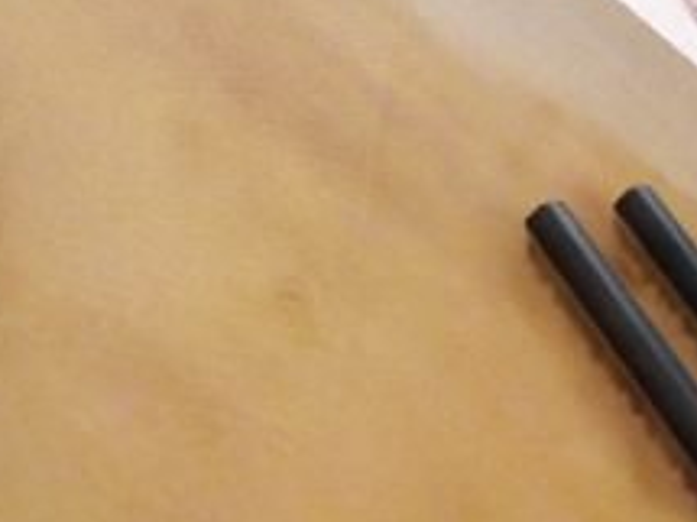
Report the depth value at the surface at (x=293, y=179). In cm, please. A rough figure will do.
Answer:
13
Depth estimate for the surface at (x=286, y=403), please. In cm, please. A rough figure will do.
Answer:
11
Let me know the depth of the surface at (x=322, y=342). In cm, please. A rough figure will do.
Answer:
12
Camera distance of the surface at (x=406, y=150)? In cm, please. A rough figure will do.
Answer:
15
